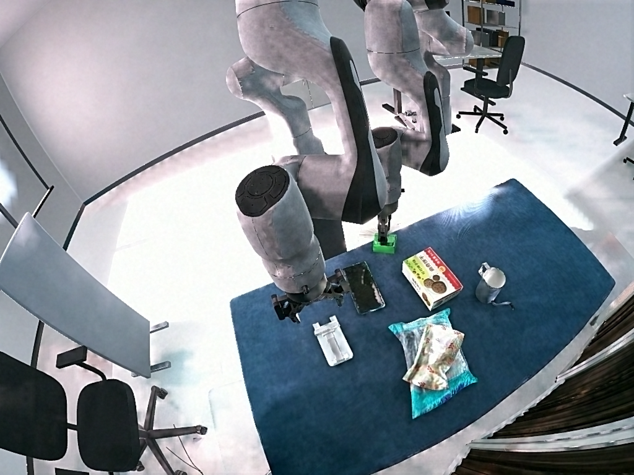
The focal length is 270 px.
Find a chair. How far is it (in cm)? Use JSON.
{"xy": [106, 401], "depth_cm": 87.7}
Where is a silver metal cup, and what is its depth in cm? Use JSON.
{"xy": [494, 274], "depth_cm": 62.8}
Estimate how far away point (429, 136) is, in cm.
53.2
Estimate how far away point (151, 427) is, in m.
1.090
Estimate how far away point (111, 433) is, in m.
0.765
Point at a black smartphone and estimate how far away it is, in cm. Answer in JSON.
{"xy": [360, 276], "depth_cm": 77.8}
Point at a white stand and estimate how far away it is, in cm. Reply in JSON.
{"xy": [335, 353], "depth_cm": 62.6}
